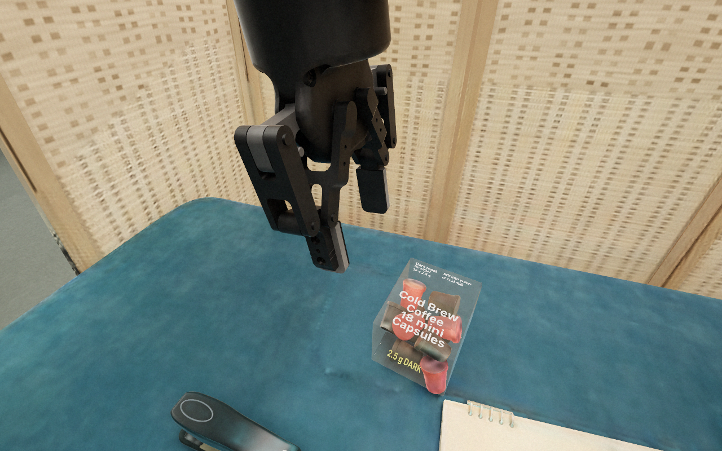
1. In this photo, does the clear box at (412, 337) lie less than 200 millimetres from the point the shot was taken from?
no
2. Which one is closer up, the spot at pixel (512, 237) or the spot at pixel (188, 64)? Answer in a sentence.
The spot at pixel (188, 64) sits closer.
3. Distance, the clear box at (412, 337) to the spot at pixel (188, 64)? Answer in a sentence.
I'd say 633 millimetres.
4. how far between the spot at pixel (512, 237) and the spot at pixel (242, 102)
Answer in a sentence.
I'd say 718 millimetres.
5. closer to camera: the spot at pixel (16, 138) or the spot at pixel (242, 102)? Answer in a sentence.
The spot at pixel (16, 138) is in front.
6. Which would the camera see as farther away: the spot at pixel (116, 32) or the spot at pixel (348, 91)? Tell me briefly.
The spot at pixel (116, 32).
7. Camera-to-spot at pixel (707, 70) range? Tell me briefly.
Around 534 millimetres.
